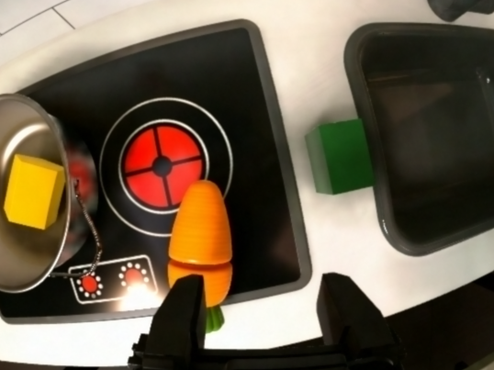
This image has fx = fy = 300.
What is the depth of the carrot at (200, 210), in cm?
16.2
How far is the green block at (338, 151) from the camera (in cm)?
16.1
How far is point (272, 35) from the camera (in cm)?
18.5
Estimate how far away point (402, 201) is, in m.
0.25
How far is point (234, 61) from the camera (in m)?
0.18
